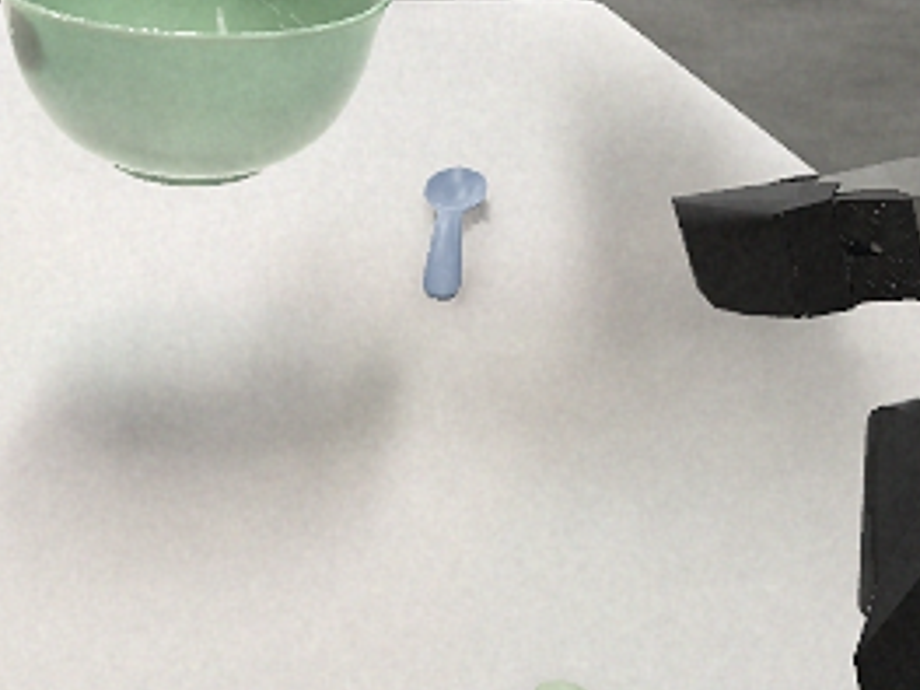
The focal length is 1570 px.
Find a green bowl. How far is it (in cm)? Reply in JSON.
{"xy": [131, 22], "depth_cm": 66.3}
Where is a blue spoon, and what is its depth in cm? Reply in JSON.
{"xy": [446, 197], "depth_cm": 92.6}
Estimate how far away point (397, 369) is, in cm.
73.2
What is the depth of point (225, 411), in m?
0.688
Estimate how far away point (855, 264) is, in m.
0.273
